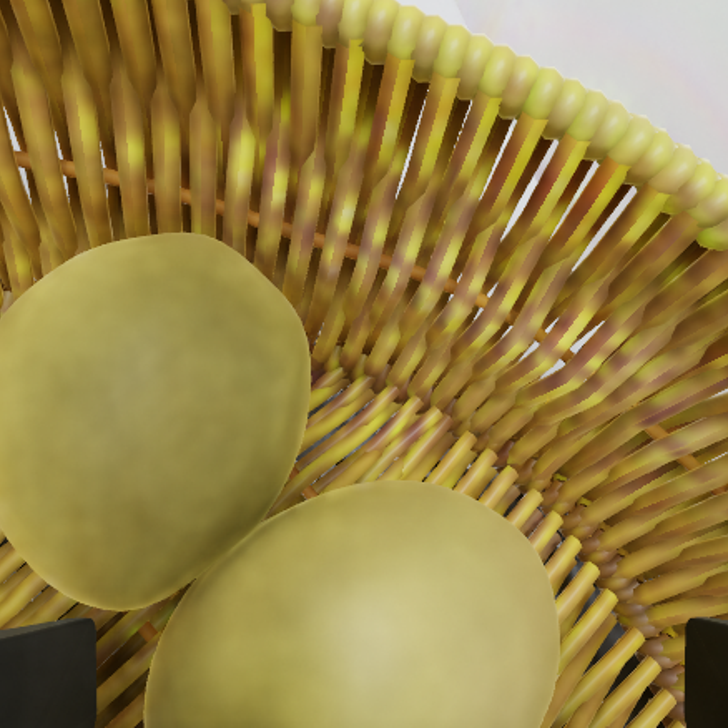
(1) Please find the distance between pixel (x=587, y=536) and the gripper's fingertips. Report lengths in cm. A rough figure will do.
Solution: 7
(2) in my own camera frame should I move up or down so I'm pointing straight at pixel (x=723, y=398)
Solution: up
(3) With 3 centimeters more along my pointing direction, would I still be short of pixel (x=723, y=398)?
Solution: no
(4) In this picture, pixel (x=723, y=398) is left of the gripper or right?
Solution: right
